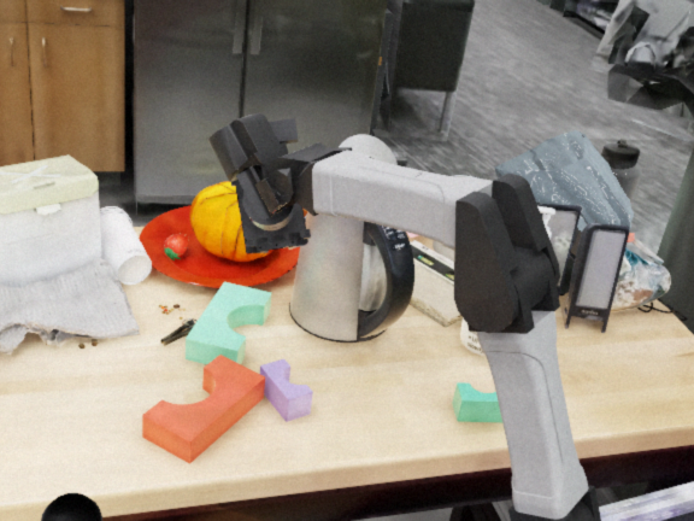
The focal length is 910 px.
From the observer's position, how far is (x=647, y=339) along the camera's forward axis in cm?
140.2

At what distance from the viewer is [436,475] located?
3.763 ft

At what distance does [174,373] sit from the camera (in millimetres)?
1199

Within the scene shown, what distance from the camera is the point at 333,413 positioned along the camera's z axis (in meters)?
1.169

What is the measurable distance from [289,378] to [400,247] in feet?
0.758

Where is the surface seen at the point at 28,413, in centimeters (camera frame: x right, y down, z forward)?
(-38.9, 18.6, 110.2)

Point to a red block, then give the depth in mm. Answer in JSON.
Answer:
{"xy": [227, 378], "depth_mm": 1147}

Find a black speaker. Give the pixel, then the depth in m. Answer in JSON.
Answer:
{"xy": [590, 285], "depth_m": 1.365}

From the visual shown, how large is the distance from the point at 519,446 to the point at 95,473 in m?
0.483

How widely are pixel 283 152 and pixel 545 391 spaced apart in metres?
0.383

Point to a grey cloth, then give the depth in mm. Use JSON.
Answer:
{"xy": [63, 311], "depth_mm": 1239}

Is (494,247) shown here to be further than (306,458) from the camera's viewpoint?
No

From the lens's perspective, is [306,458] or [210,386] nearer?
[306,458]

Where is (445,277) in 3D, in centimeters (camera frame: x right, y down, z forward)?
(15.8, 2.8, 145.6)

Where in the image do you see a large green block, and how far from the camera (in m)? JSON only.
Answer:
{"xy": [204, 339], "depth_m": 1.209}

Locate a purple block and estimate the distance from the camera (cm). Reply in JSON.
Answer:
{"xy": [281, 391], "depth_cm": 113.6}

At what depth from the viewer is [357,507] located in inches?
45.61

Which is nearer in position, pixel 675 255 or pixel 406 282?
pixel 406 282

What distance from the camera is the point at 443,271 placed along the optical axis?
1473 mm

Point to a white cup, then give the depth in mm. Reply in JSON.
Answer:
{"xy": [121, 229], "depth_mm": 1366}

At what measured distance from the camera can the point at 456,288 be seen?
83.6 cm

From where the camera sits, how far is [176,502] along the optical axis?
1047 millimetres

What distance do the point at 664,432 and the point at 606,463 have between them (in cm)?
8.9
